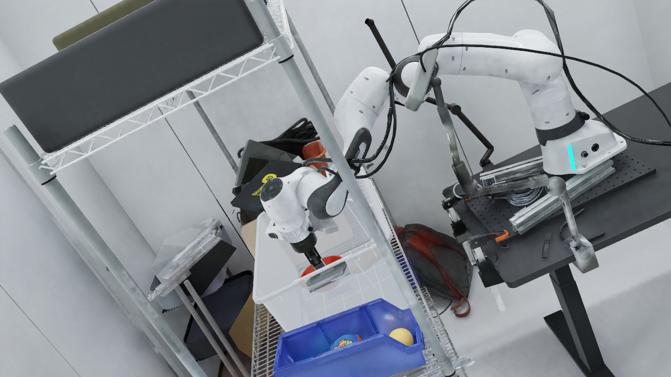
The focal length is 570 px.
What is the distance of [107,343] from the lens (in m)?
2.114

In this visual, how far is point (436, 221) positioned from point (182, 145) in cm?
125.3

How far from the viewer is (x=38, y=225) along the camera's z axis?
203.6 cm

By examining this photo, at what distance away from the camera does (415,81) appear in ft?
3.742

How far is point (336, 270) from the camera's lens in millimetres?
1406

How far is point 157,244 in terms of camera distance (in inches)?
107.03

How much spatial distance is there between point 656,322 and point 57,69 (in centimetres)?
204.7

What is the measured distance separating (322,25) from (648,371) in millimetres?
1755

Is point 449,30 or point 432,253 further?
point 432,253

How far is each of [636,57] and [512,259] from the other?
157.4cm

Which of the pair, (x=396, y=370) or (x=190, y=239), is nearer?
(x=396, y=370)

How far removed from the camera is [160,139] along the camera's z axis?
2.517 meters

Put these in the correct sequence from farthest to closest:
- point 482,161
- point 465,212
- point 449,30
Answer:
point 482,161 > point 465,212 > point 449,30

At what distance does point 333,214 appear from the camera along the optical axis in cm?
145.0

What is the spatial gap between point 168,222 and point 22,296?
903 millimetres

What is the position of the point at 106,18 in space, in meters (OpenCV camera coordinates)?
(-0.535, -0.397, 1.328)

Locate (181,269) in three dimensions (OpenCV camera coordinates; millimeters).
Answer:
(-603, 316, 2224)

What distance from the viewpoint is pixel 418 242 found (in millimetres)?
2582

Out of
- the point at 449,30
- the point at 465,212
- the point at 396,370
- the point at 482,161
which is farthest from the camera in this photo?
the point at 482,161

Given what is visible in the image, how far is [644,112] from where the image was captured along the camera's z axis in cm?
179.3

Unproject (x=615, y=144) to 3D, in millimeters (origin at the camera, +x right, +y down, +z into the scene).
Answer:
(769, -120, 1565)

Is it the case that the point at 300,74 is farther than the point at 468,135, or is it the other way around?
the point at 468,135

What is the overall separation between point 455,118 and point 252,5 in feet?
5.711
